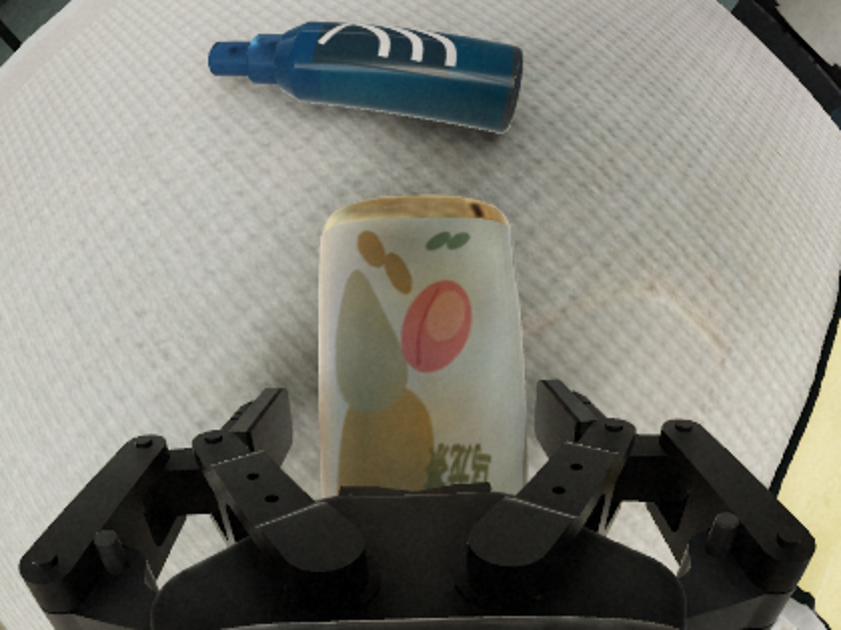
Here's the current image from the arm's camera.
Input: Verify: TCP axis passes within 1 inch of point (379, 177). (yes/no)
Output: No
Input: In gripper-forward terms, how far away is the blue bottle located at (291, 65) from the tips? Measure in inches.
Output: 1.4
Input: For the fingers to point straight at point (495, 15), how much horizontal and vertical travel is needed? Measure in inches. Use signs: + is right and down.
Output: +2.0, -7.6
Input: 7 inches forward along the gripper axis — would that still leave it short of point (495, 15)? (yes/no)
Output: No
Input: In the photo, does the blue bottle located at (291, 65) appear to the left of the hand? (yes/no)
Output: Yes
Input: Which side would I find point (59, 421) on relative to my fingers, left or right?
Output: left
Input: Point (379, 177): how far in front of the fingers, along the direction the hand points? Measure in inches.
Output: 2.1
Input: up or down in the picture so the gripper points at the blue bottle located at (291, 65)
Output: up
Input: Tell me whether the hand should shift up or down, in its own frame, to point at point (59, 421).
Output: down
